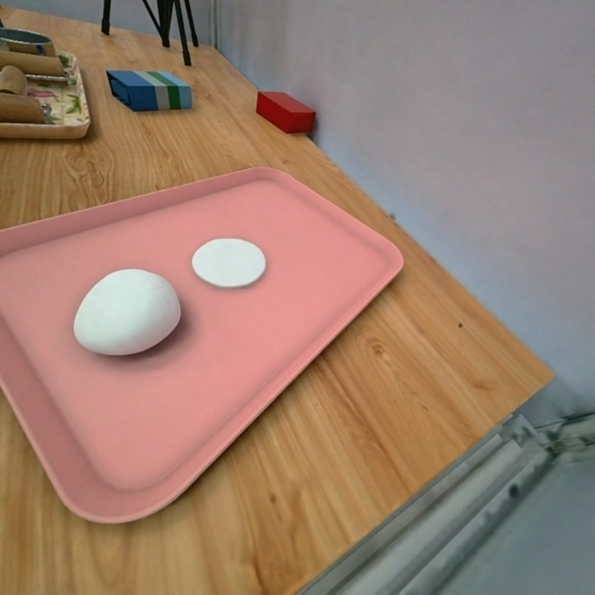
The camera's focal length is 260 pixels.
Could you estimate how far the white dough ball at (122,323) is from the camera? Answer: approx. 14.4 centimeters
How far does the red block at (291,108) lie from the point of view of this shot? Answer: approx. 45.4 centimeters
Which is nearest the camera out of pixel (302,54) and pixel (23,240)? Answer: pixel (23,240)
